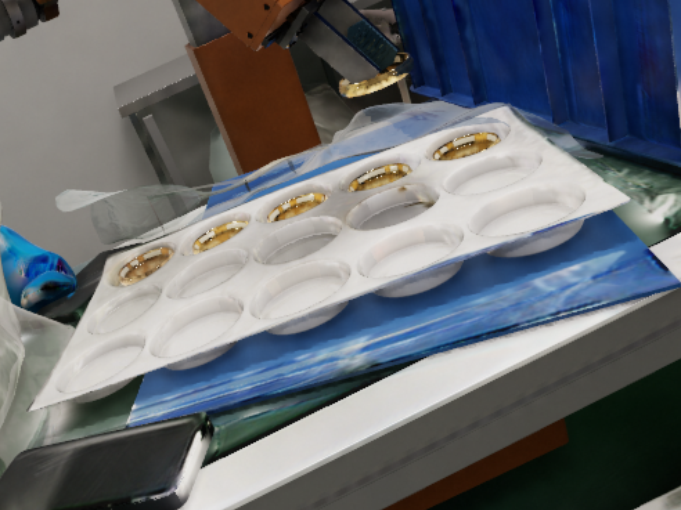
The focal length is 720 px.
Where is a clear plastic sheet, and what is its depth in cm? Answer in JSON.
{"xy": [147, 216], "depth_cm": 87.6}
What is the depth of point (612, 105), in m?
0.583
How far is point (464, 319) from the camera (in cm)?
47.2
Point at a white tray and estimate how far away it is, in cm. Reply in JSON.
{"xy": [244, 295], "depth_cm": 59.0}
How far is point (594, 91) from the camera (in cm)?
61.5
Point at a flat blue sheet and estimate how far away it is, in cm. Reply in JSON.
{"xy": [360, 329], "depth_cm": 51.2}
